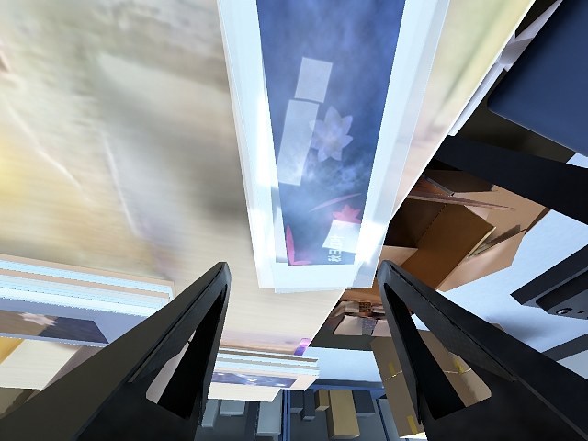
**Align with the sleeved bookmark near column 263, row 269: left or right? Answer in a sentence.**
To center on the sleeved bookmark near column 263, row 269, the arm must translate left.

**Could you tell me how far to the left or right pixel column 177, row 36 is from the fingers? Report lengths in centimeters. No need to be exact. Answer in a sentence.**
Lining my fingers up with pixel column 177, row 36 takes a sideways move of 6 cm to the left.

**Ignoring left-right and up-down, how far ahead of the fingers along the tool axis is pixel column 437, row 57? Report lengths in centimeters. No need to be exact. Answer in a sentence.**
In the pointing direction, the distance still to close between the jaws and pixel column 437, row 57 is 5 cm.

